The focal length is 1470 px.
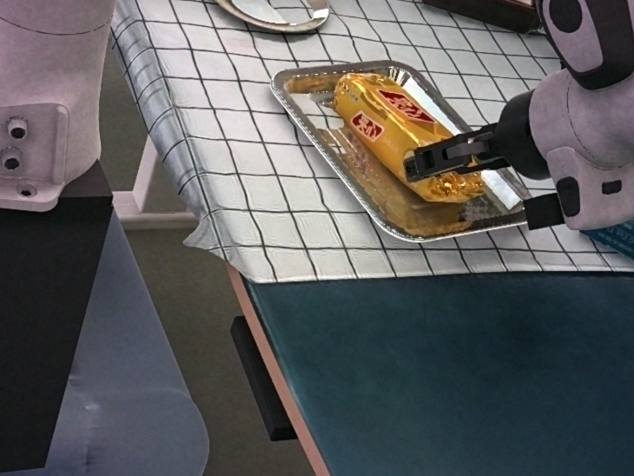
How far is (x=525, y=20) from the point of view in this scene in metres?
1.621

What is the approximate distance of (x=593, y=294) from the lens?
131.2 centimetres

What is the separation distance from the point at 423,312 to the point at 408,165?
139mm

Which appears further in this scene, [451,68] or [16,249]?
[451,68]

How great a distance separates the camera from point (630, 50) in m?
1.059

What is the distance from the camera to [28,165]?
115.2 cm

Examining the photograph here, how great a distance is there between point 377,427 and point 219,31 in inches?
20.28

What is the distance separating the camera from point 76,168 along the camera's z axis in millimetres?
1182

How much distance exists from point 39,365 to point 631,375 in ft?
1.702

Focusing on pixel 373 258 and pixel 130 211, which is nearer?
pixel 373 258

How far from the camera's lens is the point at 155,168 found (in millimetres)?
2270

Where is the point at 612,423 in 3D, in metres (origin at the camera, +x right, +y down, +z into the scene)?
(0.239, 0.150, 1.188)

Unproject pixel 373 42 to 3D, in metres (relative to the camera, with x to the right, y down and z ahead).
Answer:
(0.059, -0.203, 1.526)

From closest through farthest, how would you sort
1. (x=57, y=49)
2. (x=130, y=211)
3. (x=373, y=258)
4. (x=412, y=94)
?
(x=57, y=49), (x=373, y=258), (x=412, y=94), (x=130, y=211)

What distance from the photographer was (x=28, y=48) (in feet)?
3.591

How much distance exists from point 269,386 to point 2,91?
0.305 m

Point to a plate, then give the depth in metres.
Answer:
[237, 0], 1.514 metres

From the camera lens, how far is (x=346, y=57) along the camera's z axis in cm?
148.6
